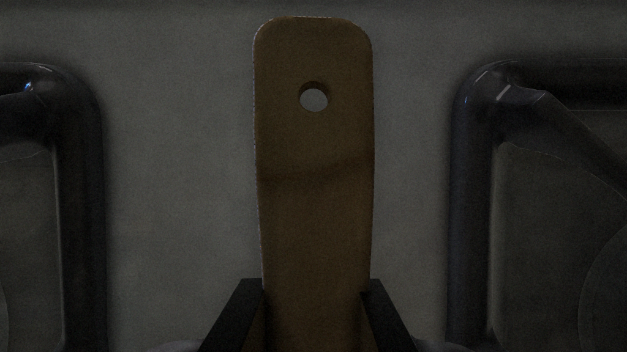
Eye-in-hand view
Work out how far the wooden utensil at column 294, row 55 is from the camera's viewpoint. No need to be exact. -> 3 in or so.
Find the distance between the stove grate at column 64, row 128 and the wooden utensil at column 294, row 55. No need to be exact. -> Somewhere around 4 in.
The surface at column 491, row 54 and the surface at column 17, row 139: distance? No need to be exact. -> roughly 7 in
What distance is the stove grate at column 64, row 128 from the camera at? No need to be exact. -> Close to 5 in.
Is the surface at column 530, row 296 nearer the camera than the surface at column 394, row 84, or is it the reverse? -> The surface at column 394, row 84 is closest.
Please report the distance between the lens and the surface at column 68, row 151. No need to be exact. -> The depth is 5 in.
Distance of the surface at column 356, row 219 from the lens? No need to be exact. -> 3 in from the camera.
